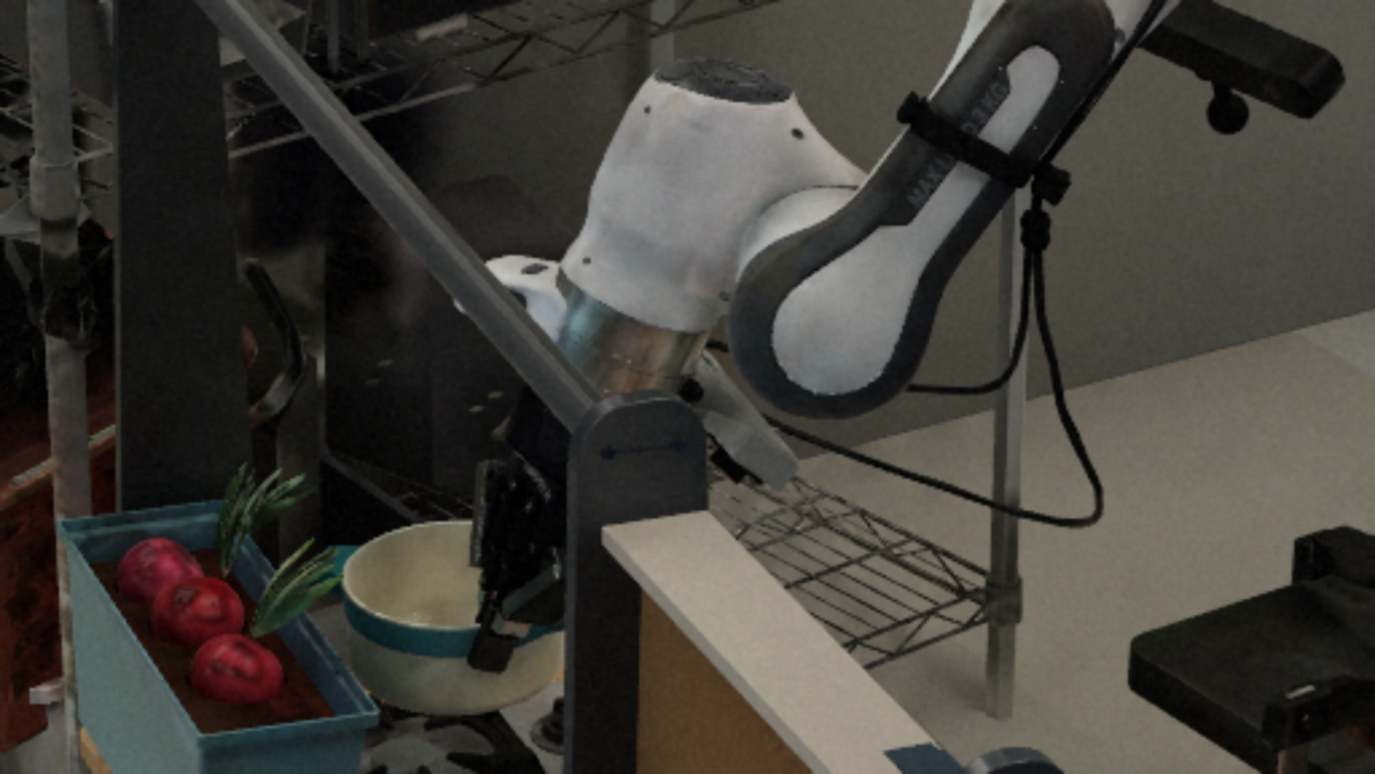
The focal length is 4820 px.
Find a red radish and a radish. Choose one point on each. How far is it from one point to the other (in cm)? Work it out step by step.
Red radish: at (200, 616), depth ≈ 258.3 cm
Radish: at (210, 675), depth ≈ 253.1 cm
Offset in the image plane ≈ 3.1 cm
Depth offset = 258.3 - 253.1 = 5.2 cm
Distance = √(offset in the image plane² + depth offset²) = √(3.1² + 5.2²) = 6.1 cm
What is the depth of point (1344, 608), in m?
2.67
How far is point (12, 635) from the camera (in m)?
3.42
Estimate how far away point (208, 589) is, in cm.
259.3
